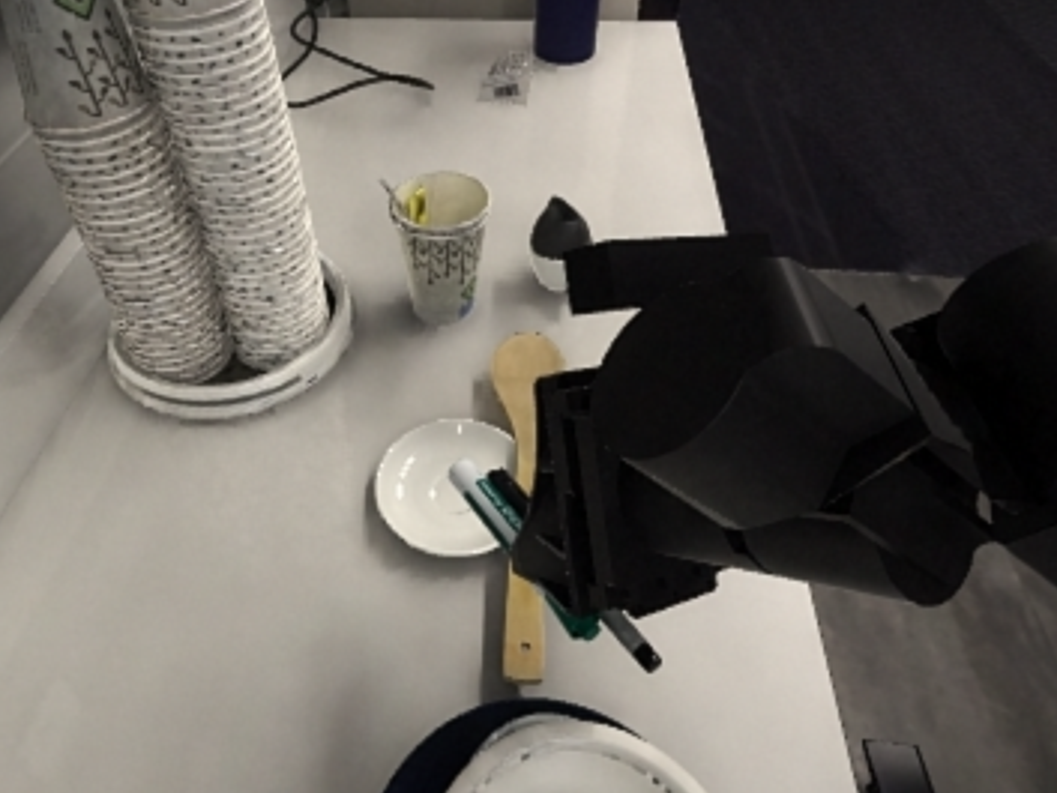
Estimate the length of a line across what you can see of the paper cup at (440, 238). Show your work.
Physical size ~ 14.3 cm
Edge pixels: (440, 170), (440, 325)
Apparent size = 325 - 170 = 155 px
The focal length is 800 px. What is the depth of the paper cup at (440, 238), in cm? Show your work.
Distance from the camera = focal length * physical size / apparent size = 800 * 14.3 / 155 = 73.8 cm
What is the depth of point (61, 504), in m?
0.623
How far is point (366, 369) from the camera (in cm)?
71.7
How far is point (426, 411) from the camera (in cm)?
67.7
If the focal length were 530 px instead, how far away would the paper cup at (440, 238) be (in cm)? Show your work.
Distance from the camera = focal length * physical size / apparent size = 530 * 14.3 / 155 = 48.9 cm
